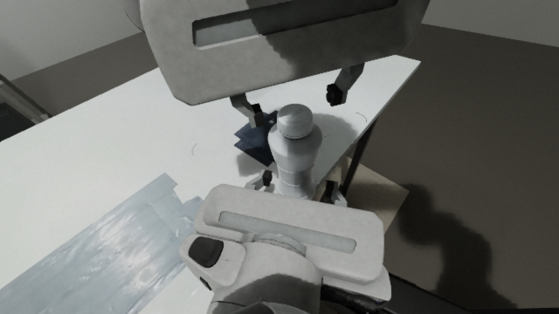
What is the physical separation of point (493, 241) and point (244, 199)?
1.359 m

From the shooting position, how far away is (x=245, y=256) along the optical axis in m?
0.164

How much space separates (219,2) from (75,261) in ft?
1.413

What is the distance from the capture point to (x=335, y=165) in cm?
40.6

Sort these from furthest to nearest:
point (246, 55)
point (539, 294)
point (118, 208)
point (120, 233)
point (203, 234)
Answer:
point (539, 294) → point (118, 208) → point (120, 233) → point (203, 234) → point (246, 55)

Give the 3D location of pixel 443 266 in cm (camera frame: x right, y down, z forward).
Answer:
(75.6, 50.6, 92.7)

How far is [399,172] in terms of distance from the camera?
4.102 feet

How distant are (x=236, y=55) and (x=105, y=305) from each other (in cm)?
37.2

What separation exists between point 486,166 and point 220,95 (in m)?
1.704

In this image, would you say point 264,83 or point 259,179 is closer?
point 264,83

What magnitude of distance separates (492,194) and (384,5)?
4.963 feet

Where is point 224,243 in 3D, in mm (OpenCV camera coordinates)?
(-49, 77, 179)

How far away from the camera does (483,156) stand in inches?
50.29

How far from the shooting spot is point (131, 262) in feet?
1.008

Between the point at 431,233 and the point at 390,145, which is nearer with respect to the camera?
the point at 431,233

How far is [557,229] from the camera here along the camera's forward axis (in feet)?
3.240

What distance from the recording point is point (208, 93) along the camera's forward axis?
0.150 m

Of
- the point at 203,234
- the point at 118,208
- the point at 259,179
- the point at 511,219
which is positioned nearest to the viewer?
the point at 203,234

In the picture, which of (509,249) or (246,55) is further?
(509,249)

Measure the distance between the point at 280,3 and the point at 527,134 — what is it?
81.97 inches

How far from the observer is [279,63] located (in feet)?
0.489

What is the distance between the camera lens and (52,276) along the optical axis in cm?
30.4

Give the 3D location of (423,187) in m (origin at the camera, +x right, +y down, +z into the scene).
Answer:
(0.843, 0.177, 1.178)
